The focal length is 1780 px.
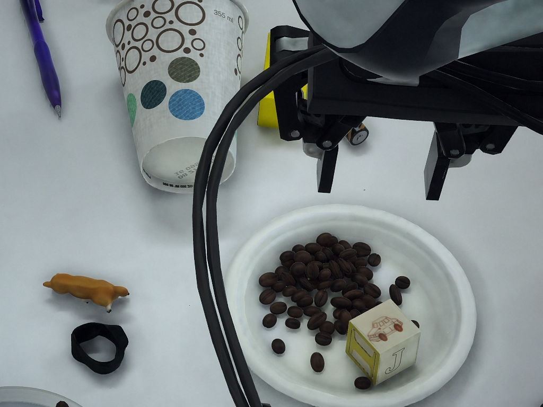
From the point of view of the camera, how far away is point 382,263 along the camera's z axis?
1.089 meters

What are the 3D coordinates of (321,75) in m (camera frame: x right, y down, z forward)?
(0.022, -0.056, 0.779)

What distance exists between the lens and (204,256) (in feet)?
2.285

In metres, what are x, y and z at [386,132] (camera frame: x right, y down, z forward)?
(0.075, -0.046, 1.163)

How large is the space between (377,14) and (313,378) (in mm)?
416

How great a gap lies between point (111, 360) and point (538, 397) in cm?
24.9

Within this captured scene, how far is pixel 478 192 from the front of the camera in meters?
1.137

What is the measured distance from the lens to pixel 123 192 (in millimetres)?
1112

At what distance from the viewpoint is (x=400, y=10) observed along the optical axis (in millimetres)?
640

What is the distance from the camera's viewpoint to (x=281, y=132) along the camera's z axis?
92.5 cm

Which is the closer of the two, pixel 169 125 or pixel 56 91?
pixel 169 125

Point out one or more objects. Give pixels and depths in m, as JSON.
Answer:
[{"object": "purple pen", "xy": [34, 10], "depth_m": 1.195}, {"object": "black ring", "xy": [95, 329], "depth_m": 1.029}, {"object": "alphabet block", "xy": [383, 328], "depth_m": 1.020}]

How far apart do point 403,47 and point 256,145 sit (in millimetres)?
494

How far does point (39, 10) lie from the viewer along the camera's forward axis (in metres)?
1.206

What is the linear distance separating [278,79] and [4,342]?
13.80 inches

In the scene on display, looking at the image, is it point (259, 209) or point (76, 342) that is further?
point (259, 209)

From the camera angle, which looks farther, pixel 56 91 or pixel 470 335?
pixel 56 91

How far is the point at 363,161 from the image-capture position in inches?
45.08
